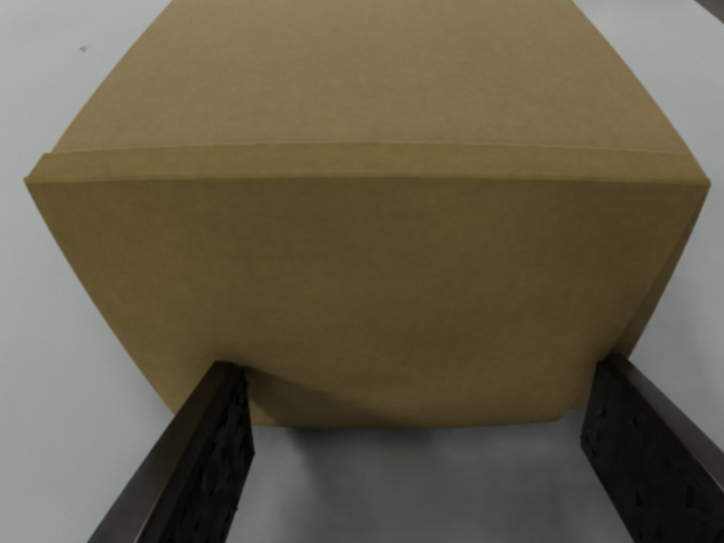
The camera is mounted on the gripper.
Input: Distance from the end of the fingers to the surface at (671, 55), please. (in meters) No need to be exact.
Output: 0.30 meters
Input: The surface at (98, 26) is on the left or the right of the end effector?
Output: left
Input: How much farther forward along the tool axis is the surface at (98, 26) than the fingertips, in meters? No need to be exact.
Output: 0.25 meters
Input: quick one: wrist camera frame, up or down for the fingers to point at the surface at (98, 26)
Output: up
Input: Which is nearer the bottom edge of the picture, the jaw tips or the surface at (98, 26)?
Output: the jaw tips
